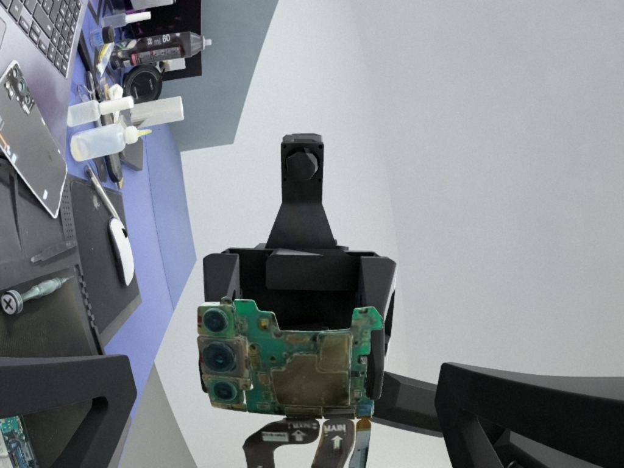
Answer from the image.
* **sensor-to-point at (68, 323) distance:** 22.9 centimetres
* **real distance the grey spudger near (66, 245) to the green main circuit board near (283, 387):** 27.3 centimetres
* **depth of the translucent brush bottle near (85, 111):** 28.1 centimetres
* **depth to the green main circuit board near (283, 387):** 10.3 centimetres
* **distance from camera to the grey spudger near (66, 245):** 24.5 centimetres
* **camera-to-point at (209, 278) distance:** 14.8 centimetres
